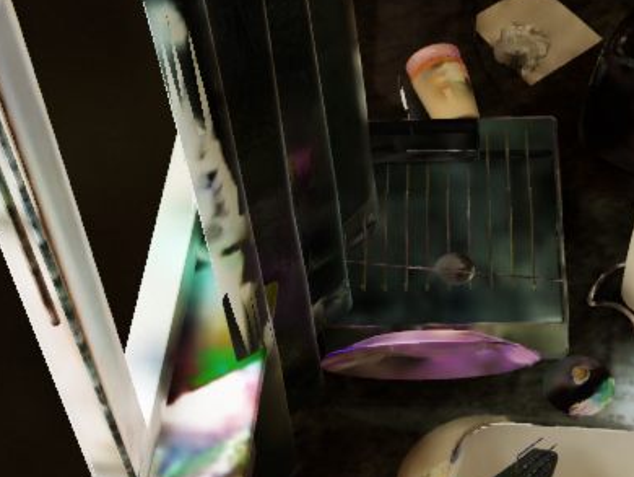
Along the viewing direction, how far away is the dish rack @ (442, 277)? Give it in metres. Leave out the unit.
1.73

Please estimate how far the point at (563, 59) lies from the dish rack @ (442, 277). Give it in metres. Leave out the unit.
0.51

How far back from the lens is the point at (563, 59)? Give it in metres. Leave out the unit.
2.08

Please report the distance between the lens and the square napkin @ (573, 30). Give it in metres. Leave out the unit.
2.11

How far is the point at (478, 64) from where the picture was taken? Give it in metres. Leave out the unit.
2.09

